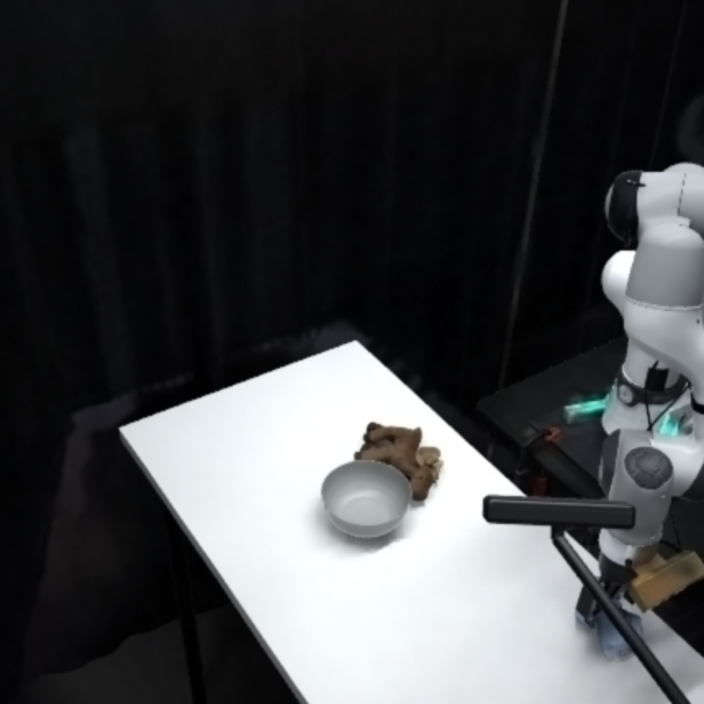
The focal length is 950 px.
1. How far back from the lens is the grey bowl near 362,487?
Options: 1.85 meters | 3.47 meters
1.85 meters
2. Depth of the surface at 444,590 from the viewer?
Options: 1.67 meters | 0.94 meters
1.67 meters
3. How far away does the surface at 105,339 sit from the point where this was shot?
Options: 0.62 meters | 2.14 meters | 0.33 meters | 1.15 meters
2.14 meters
